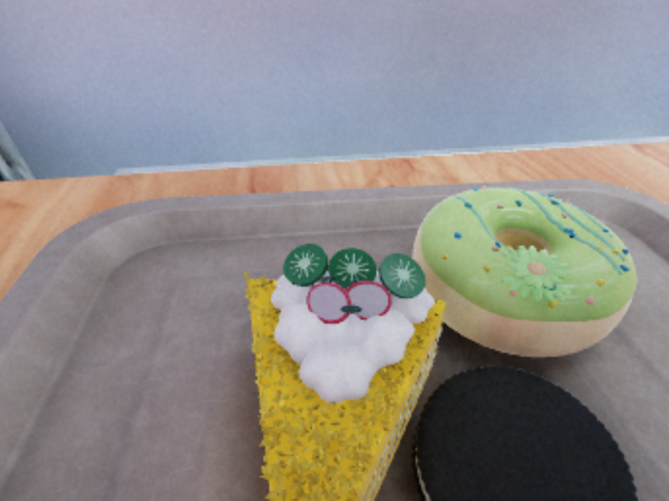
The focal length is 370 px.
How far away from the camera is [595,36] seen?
29.1 cm

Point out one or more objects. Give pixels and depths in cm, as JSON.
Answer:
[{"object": "yellow toy cake", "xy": [320, 357], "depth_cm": 7.2}, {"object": "green round toy pastry", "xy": [506, 269], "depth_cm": 9.7}]

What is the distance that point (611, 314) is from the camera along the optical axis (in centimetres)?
9.2

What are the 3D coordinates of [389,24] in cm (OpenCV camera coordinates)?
(4.2, -15.2, 27.1)

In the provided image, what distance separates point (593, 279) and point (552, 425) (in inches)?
1.61

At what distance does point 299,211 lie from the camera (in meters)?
0.164

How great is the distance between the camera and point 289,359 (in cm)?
7.7

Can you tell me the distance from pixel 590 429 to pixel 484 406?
2.4 cm

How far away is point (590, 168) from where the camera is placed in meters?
0.217

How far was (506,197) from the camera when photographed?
12.8 centimetres

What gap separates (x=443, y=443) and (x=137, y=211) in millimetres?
144

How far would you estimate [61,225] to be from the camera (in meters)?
0.175

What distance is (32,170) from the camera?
0.982 ft

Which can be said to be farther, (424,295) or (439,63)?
(439,63)

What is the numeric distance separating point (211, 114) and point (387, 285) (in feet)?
0.833

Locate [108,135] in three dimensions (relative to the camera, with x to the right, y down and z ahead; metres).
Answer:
(-0.158, -0.077, 0.291)

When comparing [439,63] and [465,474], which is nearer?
[465,474]
